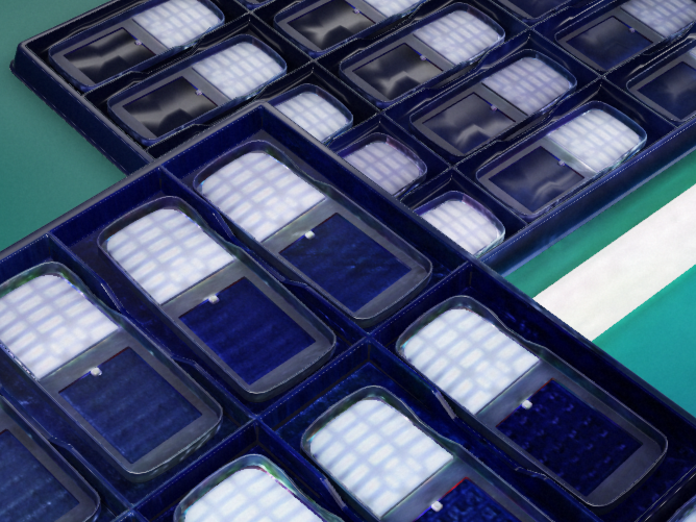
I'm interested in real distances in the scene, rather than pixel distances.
From the spot at pixel (184, 74) to the spot at pixel (477, 375) it is 17.1 inches.
Measured from the camera, the handset located at (54, 343) is 26.7 inches away.
Seen from the camera, of the phone shell located at (243, 67) and the spot at pixel (202, 216) the further one is the phone shell located at (243, 67).
When the spot at pixel (599, 368) and the spot at pixel (32, 47) are compared by camera distance, the farther is the spot at pixel (32, 47).
Measured from the camera, the spot at pixel (477, 375) is 26.7 inches away.
The camera sees the spot at pixel (503, 61) at a depth of 41.7 inches.
Along the camera's viewing axis, the spot at pixel (184, 74) is 40.9 inches out.
The depth of the spot at pixel (627, 2) is 44.1 inches.
